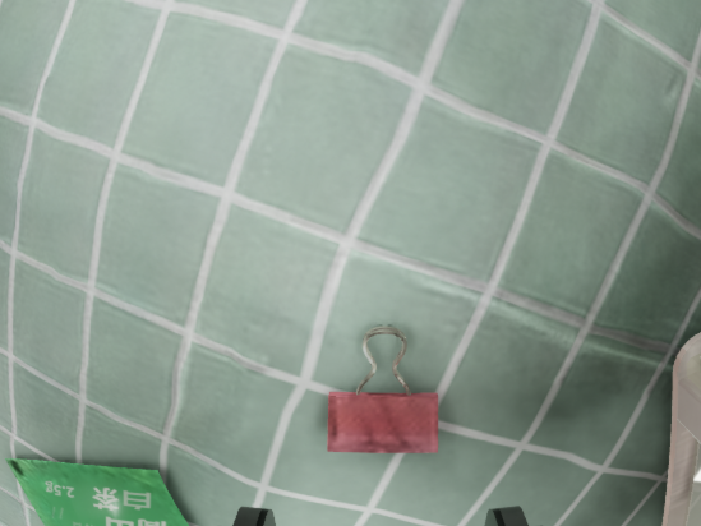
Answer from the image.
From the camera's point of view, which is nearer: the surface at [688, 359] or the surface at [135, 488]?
the surface at [688, 359]
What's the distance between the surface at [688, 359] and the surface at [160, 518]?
21.4 cm
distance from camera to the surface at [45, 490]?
15.9 cm
